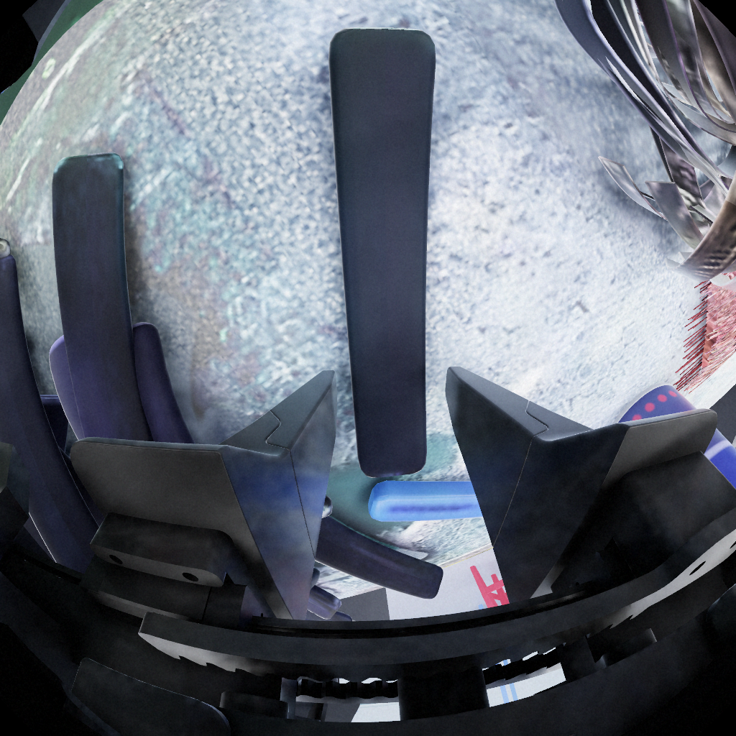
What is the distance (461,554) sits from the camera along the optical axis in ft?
0.720

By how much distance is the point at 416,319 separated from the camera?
10.6 cm

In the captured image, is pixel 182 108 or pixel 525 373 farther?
pixel 525 373

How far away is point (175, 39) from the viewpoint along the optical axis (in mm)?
56

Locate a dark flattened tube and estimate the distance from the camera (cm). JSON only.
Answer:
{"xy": [387, 271], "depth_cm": 9.7}

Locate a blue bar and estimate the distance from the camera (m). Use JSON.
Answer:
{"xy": [456, 504], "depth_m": 0.157}

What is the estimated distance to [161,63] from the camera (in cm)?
6.0

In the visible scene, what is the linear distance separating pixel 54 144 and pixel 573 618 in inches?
6.85

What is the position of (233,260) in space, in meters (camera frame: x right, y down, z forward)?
(-0.043, -0.034, 0.099)

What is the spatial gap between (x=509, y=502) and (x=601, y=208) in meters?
0.109

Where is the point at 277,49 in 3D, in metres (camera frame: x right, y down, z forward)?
(-0.026, -0.092, 0.065)

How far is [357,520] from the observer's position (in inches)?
6.90

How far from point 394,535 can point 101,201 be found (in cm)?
21.4

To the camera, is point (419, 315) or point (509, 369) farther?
point (509, 369)

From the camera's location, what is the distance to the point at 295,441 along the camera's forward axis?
0.062 m

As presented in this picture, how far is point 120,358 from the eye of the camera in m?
0.091

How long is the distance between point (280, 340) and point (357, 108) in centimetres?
7.8

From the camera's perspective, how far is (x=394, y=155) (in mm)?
76

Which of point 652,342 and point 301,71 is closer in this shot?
point 301,71
